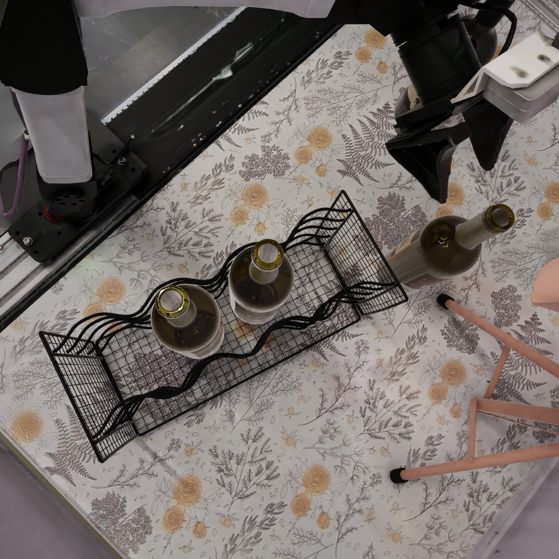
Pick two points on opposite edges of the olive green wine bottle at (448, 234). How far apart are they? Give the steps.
True size ≈ 7.2 cm
Endpoints: (438, 216), (469, 269)
Apparent size = √((469 − 438)² + (269 − 216)²) = 61 px
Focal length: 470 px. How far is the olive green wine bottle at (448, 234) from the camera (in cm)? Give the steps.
Depth = focal length × true size ÷ apparent size = 470 × 7.2 ÷ 61 = 55.5 cm
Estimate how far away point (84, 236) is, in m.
0.710
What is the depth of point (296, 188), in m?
0.759
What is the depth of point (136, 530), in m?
0.647
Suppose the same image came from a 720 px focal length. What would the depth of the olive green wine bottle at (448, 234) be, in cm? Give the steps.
Depth = focal length × true size ÷ apparent size = 720 × 7.2 ÷ 61 = 85.0 cm
